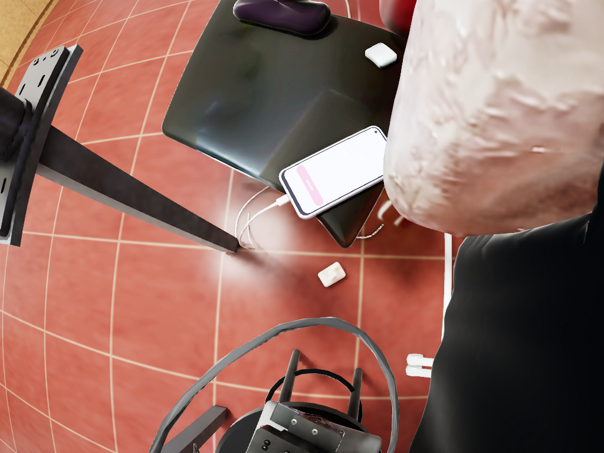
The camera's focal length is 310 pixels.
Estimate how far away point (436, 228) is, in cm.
38.8
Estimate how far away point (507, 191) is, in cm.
24.8
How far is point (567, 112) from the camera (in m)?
0.121
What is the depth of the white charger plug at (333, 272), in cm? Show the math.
Physical size ≈ 6.3 cm
Opposite edges: (321, 280), (342, 268)
Apparent size = sqrt((342 - 321)^2 + (280 - 268)^2) = 24 px
Distance from the camera = focal length * physical size / apparent size = 310 * 6.3 / 24 = 81.4 cm
